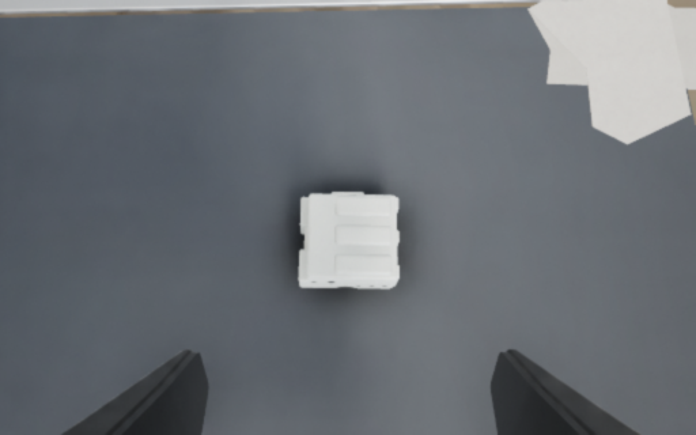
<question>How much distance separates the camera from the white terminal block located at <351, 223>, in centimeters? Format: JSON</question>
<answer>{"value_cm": 17.2}</answer>
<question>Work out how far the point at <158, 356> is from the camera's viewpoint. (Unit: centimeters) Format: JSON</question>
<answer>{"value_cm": 17.2}</answer>
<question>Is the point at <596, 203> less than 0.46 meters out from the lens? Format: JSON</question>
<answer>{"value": true}</answer>
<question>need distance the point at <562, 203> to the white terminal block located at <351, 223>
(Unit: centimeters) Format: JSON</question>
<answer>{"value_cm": 6.2}</answer>
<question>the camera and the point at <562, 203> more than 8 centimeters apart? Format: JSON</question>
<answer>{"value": true}</answer>
